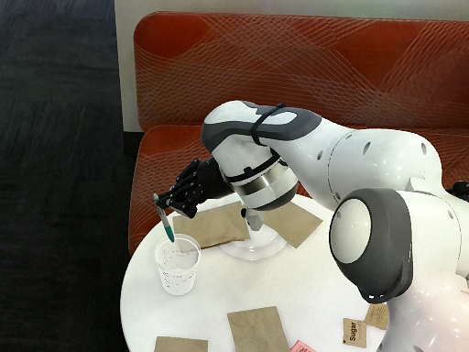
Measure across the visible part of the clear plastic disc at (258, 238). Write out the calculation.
Actual span ≈ 11.0 cm
Edges: (236, 258), (271, 228)
Span in the image = √((271 - 236)² + (258 - 228)²) = 46 px
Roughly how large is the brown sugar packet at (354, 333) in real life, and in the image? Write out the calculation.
Actual span ≈ 5.9 cm
Edges: (354, 346), (355, 319)
Span in the image = √((355 - 354)² + (346 - 319)²) = 27 px
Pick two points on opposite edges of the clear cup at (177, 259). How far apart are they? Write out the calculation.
Actual span ≈ 13.0 cm
Edges: (177, 233), (177, 294)
Span in the image = 294 - 233 = 61 px
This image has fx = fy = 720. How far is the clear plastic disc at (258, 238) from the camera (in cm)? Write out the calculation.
Depth = focal length × actual span / span in the image = 720 × 11.0 / 46 = 172.2 cm
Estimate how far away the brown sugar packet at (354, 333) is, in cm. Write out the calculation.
Depth = focal length × actual span / span in the image = 720 × 5.9 / 27 = 157.3 cm
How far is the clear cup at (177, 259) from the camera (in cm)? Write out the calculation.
Depth = focal length × actual span / span in the image = 720 × 13.0 / 61 = 153.4 cm
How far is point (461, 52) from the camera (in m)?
2.113
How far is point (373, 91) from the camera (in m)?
2.213
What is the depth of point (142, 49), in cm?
210.0
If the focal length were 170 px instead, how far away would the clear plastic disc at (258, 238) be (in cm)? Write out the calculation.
Depth = focal length × actual span / span in the image = 170 × 11.0 / 46 = 40.7 cm
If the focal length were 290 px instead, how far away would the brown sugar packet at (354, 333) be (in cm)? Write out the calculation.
Depth = focal length × actual span / span in the image = 290 × 5.9 / 27 = 63.4 cm
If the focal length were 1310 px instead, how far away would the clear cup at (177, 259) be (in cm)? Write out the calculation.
Depth = focal length × actual span / span in the image = 1310 × 13.0 / 61 = 279.2 cm
